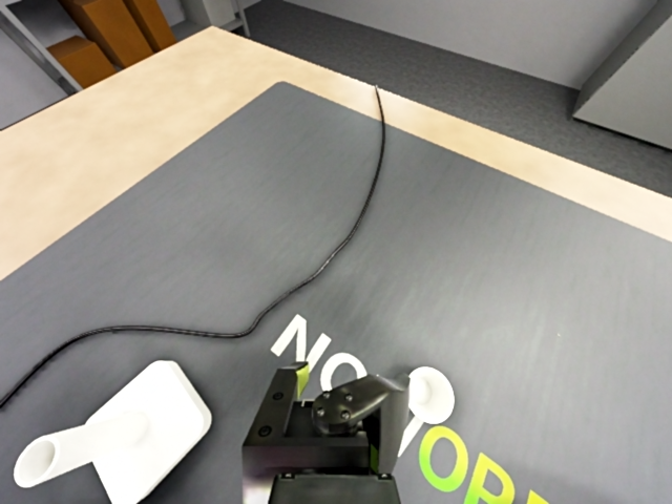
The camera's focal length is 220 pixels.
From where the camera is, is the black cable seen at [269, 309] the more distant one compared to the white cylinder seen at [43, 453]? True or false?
true
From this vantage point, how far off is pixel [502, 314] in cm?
approx. 22.3 cm
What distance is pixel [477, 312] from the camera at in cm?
approx. 22.4 cm
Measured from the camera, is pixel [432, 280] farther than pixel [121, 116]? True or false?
false
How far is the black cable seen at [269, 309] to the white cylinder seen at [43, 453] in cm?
approx. 14.7 cm
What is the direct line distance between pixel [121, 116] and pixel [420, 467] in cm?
approx. 60.0 cm
